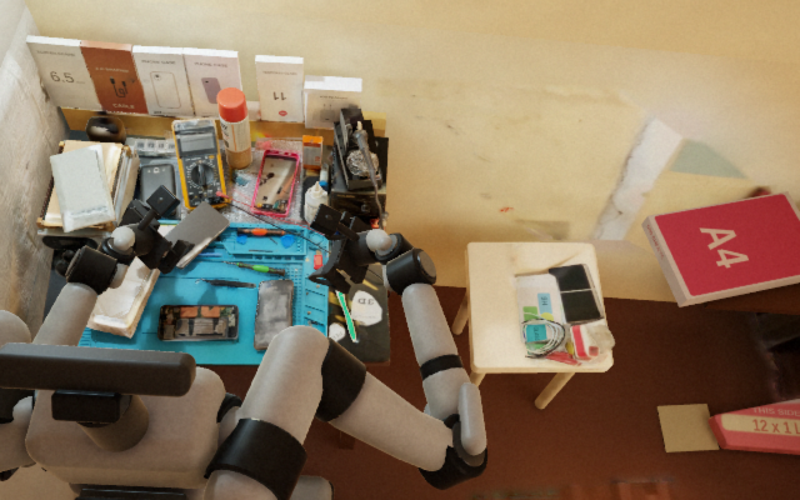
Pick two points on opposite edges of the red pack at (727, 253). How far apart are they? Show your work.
Actual size: about 23.0 cm
Endpoints: (717, 203), (736, 296)
Size in the image = sqrt((736 - 717)^2 + (296 - 203)^2) = 95 px
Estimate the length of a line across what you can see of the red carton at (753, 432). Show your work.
Actual size: about 12.6 cm
Endpoints: (753, 407), (753, 451)
Size in the image = 451 - 407 = 44 px
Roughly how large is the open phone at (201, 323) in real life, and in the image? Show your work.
Actual size: about 14.9 cm
Endpoints: (159, 323), (238, 323)
Size in the image = 238 - 159 = 79 px
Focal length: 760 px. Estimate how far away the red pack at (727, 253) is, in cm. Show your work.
Depth = focal length * actual size / size in the image = 760 * 23.0 / 95 = 184.0 cm
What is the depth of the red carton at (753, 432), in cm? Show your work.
Depth = focal length * actual size / size in the image = 760 * 12.6 / 44 = 217.6 cm
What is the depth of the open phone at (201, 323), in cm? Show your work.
Depth = focal length * actual size / size in the image = 760 * 14.9 / 79 = 143.3 cm
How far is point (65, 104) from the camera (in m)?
1.569
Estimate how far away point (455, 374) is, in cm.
107.9
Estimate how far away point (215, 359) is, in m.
1.419
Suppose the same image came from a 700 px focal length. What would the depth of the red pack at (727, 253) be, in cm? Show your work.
Depth = focal length * actual size / size in the image = 700 * 23.0 / 95 = 169.5 cm
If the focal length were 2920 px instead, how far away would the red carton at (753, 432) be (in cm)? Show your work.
Depth = focal length * actual size / size in the image = 2920 * 12.6 / 44 = 836.2 cm
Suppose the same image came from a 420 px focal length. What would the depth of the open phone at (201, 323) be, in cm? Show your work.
Depth = focal length * actual size / size in the image = 420 * 14.9 / 79 = 79.2 cm
